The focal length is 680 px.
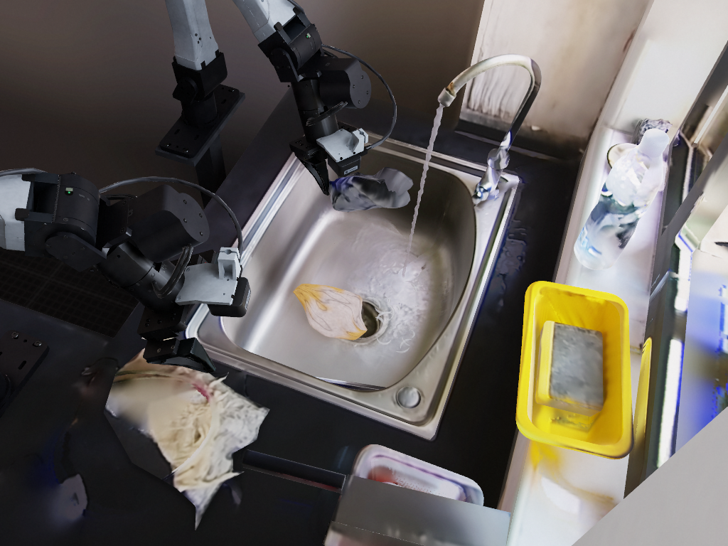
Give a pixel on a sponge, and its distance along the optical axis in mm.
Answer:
(562, 383), 818 mm

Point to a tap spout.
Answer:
(449, 94)

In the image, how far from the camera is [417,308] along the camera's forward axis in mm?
1310

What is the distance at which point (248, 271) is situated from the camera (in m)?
1.135

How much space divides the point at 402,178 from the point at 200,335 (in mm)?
394

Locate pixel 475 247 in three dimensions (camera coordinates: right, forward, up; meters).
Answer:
(0.193, 1.163, 0.043)

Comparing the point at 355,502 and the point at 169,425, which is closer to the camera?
the point at 355,502

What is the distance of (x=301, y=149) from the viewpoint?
3.596 feet

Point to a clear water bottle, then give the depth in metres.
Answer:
[607, 218], 0.882 metres

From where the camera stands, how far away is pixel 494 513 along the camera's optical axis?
70.1 cm

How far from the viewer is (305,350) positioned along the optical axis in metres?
1.244

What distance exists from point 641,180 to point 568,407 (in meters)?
0.289

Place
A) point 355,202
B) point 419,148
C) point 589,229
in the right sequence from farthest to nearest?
point 419,148 > point 355,202 > point 589,229

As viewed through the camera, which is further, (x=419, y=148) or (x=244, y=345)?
(x=419, y=148)

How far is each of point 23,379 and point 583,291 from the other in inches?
30.39

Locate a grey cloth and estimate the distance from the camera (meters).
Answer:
[361, 190], 1.054 meters

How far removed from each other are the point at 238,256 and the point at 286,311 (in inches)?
20.77

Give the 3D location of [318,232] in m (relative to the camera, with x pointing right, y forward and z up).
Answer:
(-0.095, 1.397, 0.084)

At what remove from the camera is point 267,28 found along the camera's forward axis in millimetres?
991

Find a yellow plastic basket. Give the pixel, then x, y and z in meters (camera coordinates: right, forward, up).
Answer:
(587, 437), at (0.267, 0.808, -0.197)

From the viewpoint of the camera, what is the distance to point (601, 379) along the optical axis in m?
0.825

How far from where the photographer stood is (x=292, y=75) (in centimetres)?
102.6
